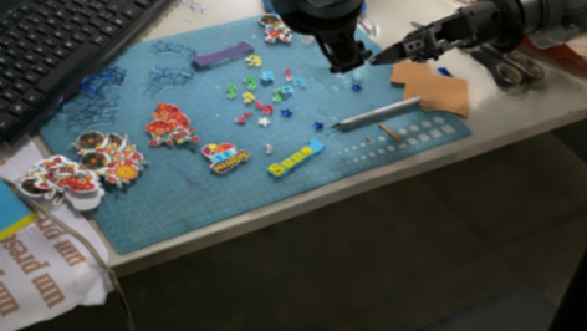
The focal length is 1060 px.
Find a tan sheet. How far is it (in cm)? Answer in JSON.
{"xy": [444, 93], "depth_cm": 128.7}
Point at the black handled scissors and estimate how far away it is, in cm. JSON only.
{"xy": [491, 60], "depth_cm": 135.6}
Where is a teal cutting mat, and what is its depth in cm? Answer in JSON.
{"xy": [188, 193], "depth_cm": 107.4}
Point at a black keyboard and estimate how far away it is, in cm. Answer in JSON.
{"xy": [0, 76], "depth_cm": 113.2}
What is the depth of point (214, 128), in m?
1.162
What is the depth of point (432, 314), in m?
2.002
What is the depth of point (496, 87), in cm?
133.0
